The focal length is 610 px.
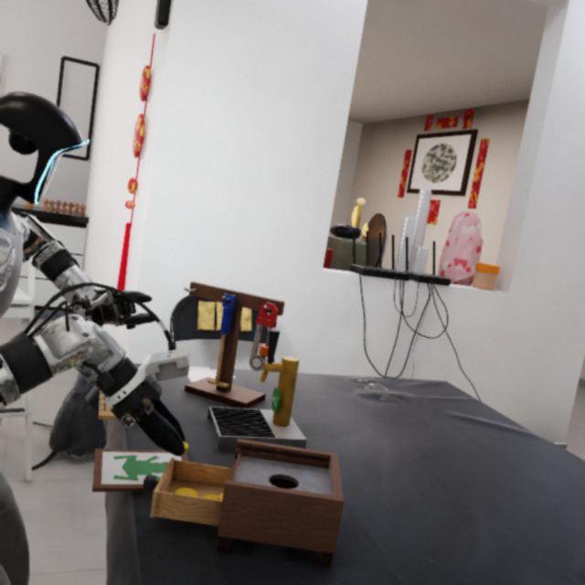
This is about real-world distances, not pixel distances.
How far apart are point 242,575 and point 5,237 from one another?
53.7 cm

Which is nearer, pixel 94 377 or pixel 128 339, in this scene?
pixel 94 377

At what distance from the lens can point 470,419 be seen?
4.628 ft

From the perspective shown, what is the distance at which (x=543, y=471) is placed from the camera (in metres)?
1.164

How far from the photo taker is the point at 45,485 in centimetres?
233.7

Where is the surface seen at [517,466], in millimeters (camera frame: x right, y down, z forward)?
(431, 333, 1167)

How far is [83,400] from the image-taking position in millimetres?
2531

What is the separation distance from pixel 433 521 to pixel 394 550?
0.397 ft

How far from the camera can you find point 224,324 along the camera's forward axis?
1255 millimetres

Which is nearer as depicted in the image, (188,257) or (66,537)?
(66,537)

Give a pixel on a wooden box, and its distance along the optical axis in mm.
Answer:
[300,505], 731 mm

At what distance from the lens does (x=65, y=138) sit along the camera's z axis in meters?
0.896

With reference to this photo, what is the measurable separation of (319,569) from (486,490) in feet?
1.384

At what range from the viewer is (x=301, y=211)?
2734mm

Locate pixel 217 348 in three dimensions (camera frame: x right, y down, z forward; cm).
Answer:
(-33.4, 24.9, 270.3)

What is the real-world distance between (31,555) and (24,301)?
925mm

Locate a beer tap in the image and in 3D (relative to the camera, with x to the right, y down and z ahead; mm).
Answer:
[281,434], at (-20, 252, 1081)

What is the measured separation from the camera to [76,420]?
2.521 metres

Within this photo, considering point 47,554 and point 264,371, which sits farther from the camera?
point 47,554
